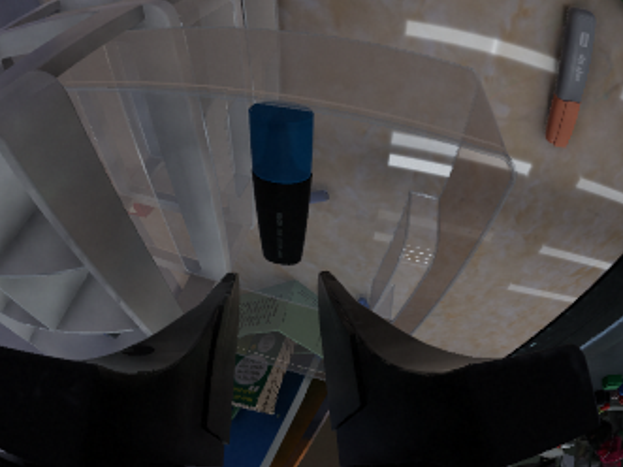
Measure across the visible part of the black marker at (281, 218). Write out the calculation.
Physical size ≈ 2.5 cm
Opposite edges: (258, 218), (306, 218)
Apparent size = 306 − 258 = 48 px
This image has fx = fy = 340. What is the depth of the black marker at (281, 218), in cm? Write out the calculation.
Distance = focal length × physical size / apparent size = 340 × 2.5 / 48 = 17.7 cm
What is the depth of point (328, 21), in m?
0.218
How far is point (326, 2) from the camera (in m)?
0.206
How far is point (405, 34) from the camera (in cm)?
20.5
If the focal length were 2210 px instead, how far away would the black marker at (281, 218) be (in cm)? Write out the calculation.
Distance = focal length × physical size / apparent size = 2210 × 2.5 / 48 = 115.1 cm
